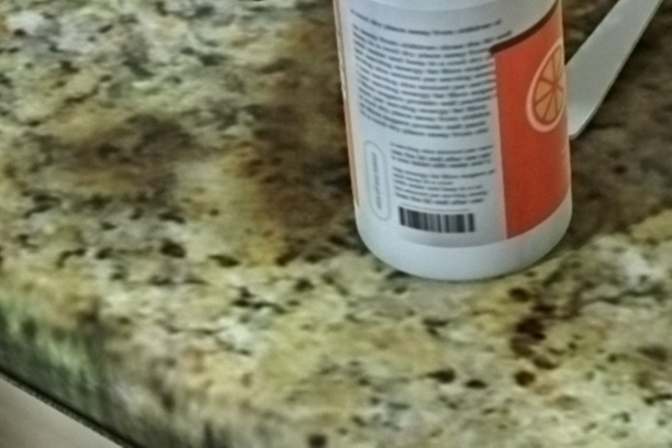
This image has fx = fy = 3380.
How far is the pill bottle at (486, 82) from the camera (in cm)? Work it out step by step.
True span ≈ 5.0 cm
Edge pixels: (342, 94), (565, 76)
Apparent span = √((565 − 342)² + (94 − 76)²) = 224 px
Depth = focal length × true span ÷ apparent span = 3380 × 5.0 ÷ 224 = 75.4 cm
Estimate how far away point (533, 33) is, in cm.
74.1
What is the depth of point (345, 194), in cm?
80.2
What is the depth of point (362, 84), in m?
0.752
